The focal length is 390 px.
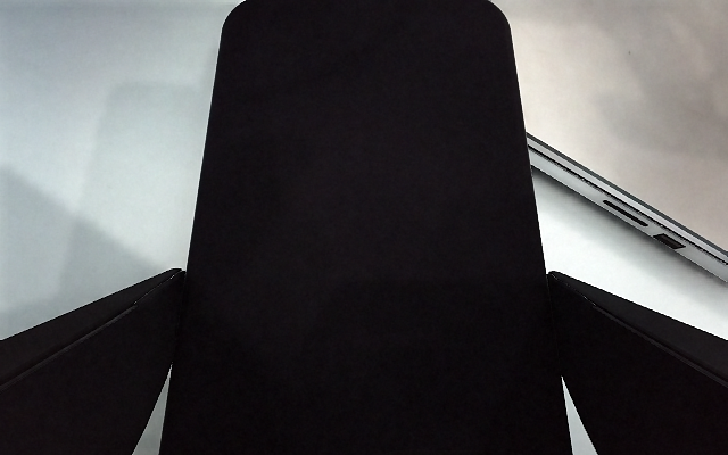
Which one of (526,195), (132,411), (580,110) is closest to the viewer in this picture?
(132,411)

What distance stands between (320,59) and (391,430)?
0.293 ft

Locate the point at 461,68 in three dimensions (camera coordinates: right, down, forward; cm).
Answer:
(2.5, -4.1, 10.0)

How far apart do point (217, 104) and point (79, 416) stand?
0.237ft

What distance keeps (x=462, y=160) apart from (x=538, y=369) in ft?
0.16

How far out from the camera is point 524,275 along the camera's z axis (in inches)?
3.29

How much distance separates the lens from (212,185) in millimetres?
91

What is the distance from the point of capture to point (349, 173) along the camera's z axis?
91 millimetres

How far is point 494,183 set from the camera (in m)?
0.09

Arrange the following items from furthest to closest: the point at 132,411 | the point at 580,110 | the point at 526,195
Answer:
the point at 580,110 → the point at 526,195 → the point at 132,411

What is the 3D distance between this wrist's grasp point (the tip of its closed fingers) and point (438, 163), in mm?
35

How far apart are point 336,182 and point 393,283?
0.03 metres

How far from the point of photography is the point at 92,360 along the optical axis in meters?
0.06

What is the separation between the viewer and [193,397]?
7.6 centimetres

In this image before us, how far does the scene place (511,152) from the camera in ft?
0.30

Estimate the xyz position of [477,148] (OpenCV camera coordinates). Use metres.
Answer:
(0.027, -0.019, 0.093)

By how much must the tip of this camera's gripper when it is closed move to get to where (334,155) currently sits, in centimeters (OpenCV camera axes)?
(-0.7, -3.3, 0.3)

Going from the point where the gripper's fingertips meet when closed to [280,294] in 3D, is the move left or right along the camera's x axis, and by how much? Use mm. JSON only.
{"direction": "left", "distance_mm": 18}

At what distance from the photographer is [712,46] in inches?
8.73

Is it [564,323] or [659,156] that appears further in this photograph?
[659,156]

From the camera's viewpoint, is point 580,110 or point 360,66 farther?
point 580,110

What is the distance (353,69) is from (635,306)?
0.267ft

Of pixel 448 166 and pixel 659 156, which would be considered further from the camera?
pixel 659 156

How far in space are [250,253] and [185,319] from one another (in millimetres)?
19

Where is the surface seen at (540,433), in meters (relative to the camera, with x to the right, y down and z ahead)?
(0.034, 0.040, 0.074)

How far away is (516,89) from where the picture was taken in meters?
0.10

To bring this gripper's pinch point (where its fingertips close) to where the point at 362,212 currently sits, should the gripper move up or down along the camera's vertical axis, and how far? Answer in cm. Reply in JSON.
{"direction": "up", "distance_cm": 1.9}
